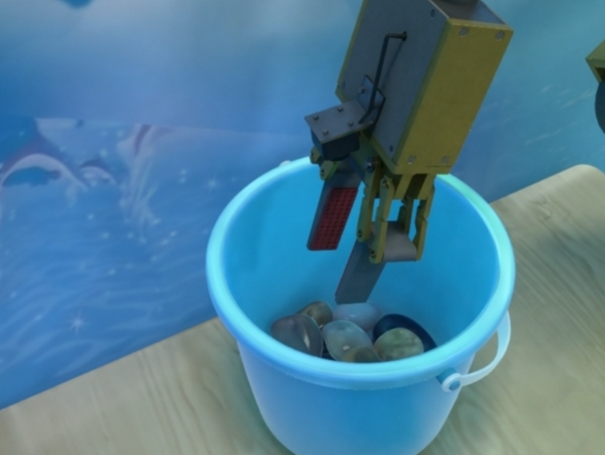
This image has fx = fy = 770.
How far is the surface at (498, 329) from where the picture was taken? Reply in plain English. 0.580 m or so.
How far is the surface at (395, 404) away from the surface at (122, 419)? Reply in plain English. Just about 0.260 m.
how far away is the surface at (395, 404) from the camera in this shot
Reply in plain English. I'd say 0.522 m.
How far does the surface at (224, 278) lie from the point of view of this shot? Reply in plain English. 0.532 m from the camera.
